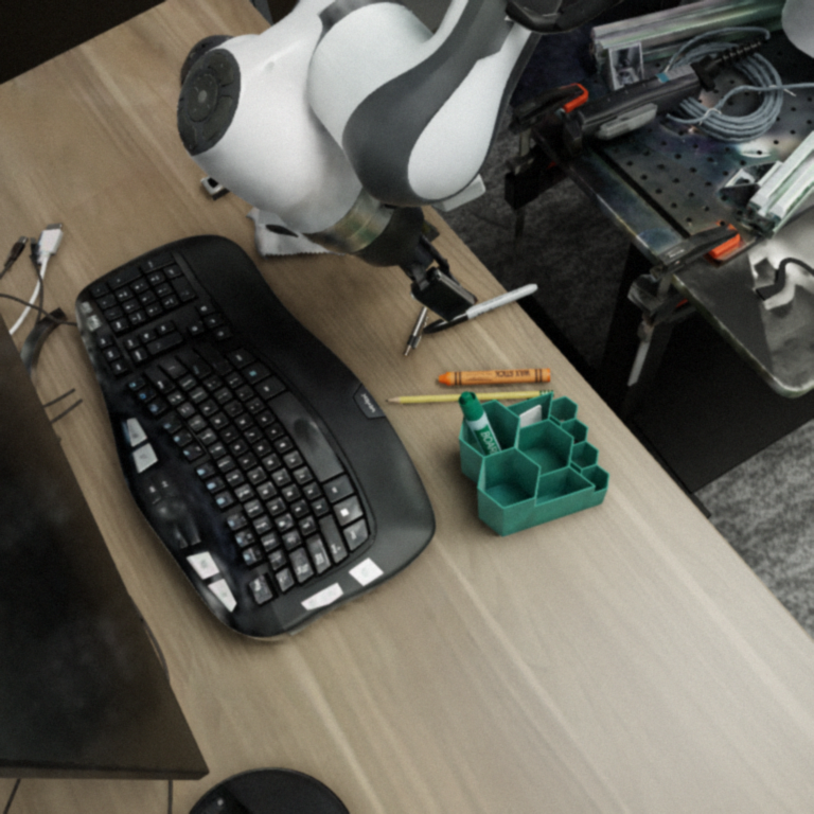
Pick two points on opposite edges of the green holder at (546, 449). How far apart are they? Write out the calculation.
Physical size ≈ 12.5 cm
Edges: (469, 477), (586, 438)
Apparent size = √((586 - 469)² + (477 - 438)²) = 123 px
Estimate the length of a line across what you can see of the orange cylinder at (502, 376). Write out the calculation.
Physical size ≈ 11.6 cm
Edges: (438, 379), (549, 375)
Apparent size = √((549 - 438)² + (379 - 375)²) = 111 px
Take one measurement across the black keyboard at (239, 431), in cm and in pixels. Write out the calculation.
Physical size ≈ 25.5 cm
Edges: (134, 502), (344, 362)
Apparent size = √((344 - 134)² + (502 - 362)²) = 252 px
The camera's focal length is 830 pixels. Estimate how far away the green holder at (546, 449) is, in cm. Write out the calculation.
Distance = focal length × physical size / apparent size = 830 × 12.5 / 123 = 84.3 cm
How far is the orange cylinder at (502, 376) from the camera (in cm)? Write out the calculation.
Distance = focal length × physical size / apparent size = 830 × 11.6 / 111 = 86.7 cm
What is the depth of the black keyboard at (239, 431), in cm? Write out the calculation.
Distance = focal length × physical size / apparent size = 830 × 25.5 / 252 = 84.0 cm
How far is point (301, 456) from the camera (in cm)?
82.4
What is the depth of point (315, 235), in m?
0.653
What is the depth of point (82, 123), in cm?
110.4
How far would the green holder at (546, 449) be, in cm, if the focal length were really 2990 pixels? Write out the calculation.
Distance = focal length × physical size / apparent size = 2990 × 12.5 / 123 = 303.9 cm
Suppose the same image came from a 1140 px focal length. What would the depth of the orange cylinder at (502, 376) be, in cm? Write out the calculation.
Distance = focal length × physical size / apparent size = 1140 × 11.6 / 111 = 119.1 cm
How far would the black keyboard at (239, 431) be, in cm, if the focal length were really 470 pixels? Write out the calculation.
Distance = focal length × physical size / apparent size = 470 × 25.5 / 252 = 47.6 cm
